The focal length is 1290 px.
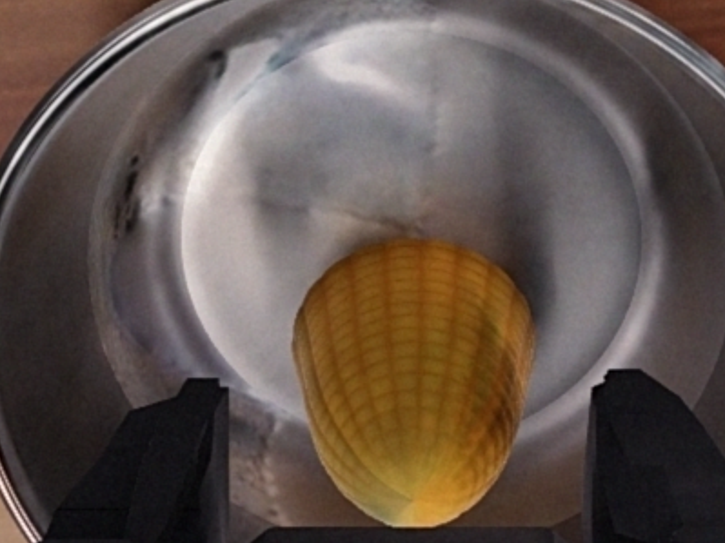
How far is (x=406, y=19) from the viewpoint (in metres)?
0.188

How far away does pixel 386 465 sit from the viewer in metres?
0.177

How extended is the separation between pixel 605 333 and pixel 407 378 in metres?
0.045

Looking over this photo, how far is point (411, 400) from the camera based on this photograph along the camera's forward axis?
179mm

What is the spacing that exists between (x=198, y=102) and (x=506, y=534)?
0.105 metres

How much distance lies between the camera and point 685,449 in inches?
6.20

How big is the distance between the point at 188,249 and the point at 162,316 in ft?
0.041

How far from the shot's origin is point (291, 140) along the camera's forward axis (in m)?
0.198

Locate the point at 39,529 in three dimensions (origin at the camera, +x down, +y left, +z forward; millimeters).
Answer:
(36, 44, 178)

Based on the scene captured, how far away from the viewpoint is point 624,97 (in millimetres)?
191

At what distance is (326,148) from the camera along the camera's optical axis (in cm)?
19.9

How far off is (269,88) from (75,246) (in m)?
0.037

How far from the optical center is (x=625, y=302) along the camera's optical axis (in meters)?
0.208

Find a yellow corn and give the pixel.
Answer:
(420, 382)

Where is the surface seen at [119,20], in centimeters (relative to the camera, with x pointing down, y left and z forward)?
(-3.7, 3.6, 19.3)
